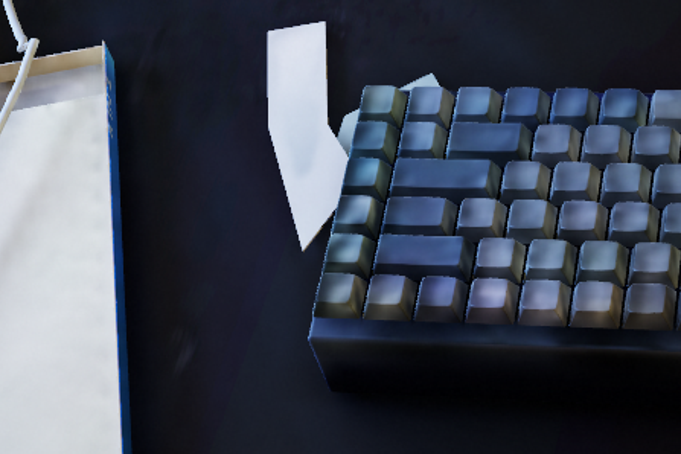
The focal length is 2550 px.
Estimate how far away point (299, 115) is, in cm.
103.3
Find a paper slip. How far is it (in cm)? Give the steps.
Position in the image: (291, 61)
Edge pixels: (272, 143), (333, 132)
Size in pixels = sqrt((333 - 272)^2 + (143 - 132)^2) = 62 px
True size ≈ 2.5 cm
Depth = focal length * true size / size in pixels = 2550 * 2.5 / 62 = 102.8 cm
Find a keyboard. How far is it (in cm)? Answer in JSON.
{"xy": [616, 197], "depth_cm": 93.9}
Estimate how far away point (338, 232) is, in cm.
95.4
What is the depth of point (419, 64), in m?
1.038
